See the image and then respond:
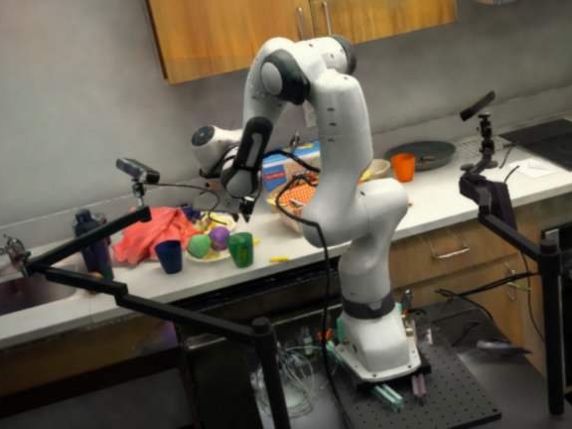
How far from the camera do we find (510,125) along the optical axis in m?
2.874

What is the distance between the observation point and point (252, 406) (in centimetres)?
222.9

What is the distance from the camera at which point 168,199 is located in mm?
2634

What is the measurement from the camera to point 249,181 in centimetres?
181.9

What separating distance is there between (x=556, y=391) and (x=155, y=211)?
4.554 feet

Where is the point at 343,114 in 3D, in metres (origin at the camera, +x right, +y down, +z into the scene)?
(0.114, -0.199, 1.503)

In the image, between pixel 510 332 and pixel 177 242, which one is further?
pixel 510 332

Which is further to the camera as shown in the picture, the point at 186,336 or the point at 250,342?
the point at 186,336

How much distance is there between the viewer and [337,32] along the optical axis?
7.354 feet

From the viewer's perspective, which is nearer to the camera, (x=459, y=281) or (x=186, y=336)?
(x=186, y=336)

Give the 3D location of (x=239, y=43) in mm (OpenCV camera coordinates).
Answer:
(-134, -496, 2179)

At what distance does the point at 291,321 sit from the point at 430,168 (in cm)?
78.3

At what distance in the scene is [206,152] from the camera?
186.9cm

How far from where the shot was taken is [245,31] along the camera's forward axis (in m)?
2.172

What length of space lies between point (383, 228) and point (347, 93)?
0.312 m

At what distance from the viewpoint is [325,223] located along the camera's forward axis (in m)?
1.558

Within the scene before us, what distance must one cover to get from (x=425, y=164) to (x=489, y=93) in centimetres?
70.5
